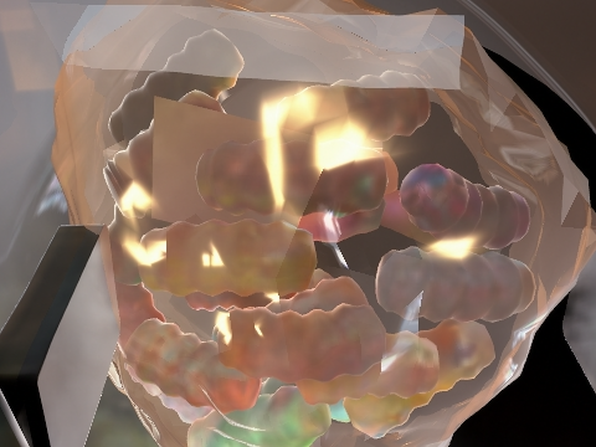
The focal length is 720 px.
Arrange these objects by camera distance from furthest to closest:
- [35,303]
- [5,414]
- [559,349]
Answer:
[559,349]
[35,303]
[5,414]

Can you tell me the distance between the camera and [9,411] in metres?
0.073

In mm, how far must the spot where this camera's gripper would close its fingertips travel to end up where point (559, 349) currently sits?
44

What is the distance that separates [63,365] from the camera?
9.2cm

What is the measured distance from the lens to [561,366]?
0.432ft

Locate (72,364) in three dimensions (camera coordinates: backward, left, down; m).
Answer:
(-0.095, 0.030, 0.019)

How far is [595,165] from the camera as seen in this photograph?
14.4cm

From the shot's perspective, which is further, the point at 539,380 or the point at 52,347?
the point at 539,380

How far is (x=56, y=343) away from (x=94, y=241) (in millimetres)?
22

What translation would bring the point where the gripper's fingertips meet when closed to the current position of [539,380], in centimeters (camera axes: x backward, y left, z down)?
(-0.6, -3.7, 2.5)

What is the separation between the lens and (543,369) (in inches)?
5.26

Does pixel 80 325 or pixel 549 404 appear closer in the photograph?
pixel 80 325

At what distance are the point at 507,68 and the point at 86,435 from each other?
3.96 inches

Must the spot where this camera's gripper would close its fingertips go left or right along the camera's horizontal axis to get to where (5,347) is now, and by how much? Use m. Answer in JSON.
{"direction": "left", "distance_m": 0.042}

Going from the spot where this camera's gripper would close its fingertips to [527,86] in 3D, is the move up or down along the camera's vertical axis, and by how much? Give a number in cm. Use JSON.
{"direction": "up", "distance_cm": 3.1}

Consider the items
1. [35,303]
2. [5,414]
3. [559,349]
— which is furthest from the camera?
[559,349]

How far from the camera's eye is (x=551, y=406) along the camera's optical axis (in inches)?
5.29

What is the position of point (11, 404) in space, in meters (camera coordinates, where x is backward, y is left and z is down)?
(-0.082, 0.033, 0.021)

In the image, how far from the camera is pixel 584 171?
144 mm

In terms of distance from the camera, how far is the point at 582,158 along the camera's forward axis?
144mm

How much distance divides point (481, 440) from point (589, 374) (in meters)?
0.038

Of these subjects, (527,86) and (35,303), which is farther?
(527,86)

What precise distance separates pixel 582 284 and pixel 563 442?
0.036 meters

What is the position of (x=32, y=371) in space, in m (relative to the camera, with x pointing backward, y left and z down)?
(-0.082, 0.030, 0.017)

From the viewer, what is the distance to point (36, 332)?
89 millimetres
